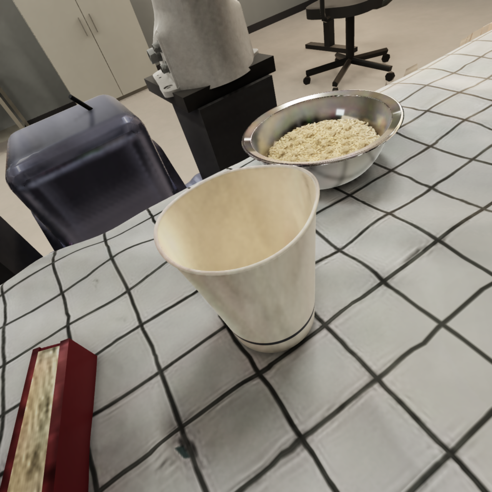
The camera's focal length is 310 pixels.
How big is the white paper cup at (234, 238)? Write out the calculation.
Actual span ≈ 8.6 cm
Endpoints: (231, 330), (238, 167)
Span in the image = √((238 − 231)² + (330 − 167)²) = 163 px
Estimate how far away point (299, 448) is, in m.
0.142
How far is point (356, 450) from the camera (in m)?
0.136
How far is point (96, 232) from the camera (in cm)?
50.1
